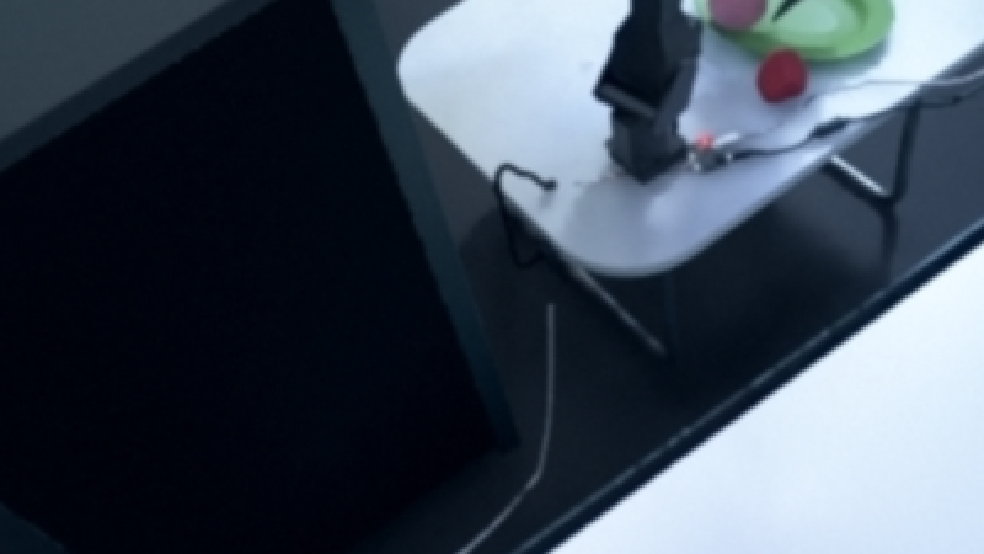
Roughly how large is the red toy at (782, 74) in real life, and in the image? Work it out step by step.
True size ≈ 5.6 cm
Edge pixels: (782, 49), (782, 103)
Size in pixels = 103 - 49 = 54 px
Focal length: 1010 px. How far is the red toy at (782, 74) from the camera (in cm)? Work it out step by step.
Depth = focal length · true size / size in pixels = 1010 · 5.6 / 54 = 104.7 cm
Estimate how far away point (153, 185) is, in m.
0.740
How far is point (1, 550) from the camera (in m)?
1.224
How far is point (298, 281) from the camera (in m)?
0.894
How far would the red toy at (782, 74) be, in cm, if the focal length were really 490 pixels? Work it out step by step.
Depth = focal length · true size / size in pixels = 490 · 5.6 / 54 = 50.8 cm
